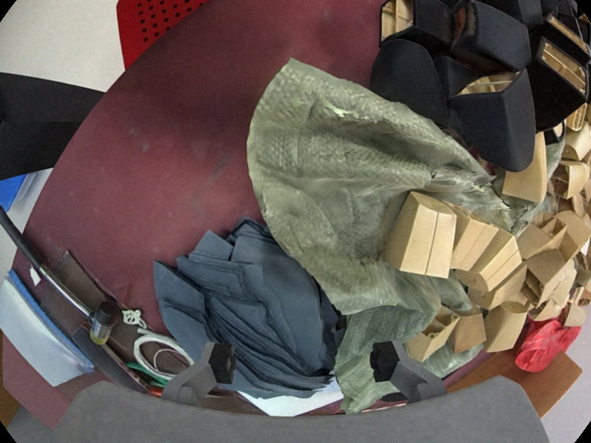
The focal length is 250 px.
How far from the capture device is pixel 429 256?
0.640ft

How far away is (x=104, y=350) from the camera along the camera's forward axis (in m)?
0.244

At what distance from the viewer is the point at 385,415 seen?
0.219 feet

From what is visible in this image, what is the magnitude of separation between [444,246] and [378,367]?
0.455 feet

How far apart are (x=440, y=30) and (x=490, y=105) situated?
84 millimetres

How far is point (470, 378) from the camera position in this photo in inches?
14.35

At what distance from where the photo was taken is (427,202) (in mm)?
211

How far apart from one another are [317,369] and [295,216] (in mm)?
185

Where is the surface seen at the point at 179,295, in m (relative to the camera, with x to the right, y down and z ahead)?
(-0.119, 0.076, 0.226)

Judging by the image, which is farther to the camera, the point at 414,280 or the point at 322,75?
the point at 414,280

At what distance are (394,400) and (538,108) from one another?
0.507 meters

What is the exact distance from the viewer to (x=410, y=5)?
150 mm

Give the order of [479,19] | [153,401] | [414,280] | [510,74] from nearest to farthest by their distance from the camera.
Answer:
[153,401] < [479,19] < [510,74] < [414,280]

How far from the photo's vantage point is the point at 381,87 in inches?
6.73

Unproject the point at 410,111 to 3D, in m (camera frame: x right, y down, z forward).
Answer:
(0.075, -0.072, 0.139)

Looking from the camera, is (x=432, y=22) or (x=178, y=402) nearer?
(x=178, y=402)

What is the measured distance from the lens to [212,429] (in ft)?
0.199
